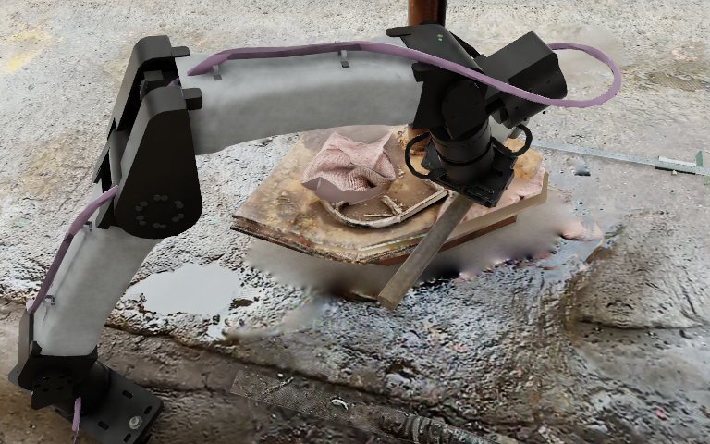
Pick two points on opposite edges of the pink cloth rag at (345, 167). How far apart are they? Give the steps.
True span ≈ 11.7 cm
Edges: (305, 170), (391, 165)
Span in the image = sqrt((391 - 305)^2 + (170 - 165)^2) = 86 px
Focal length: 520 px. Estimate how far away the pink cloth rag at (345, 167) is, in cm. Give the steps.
Depth = focal length * true span / span in the image = 520 * 11.7 / 86 = 70.7 cm
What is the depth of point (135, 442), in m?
0.59
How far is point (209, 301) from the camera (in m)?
0.71
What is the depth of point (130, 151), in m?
0.36
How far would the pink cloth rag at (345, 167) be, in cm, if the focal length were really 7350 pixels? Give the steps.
Depth = focal length * true span / span in the image = 7350 * 11.7 / 86 = 999.9 cm
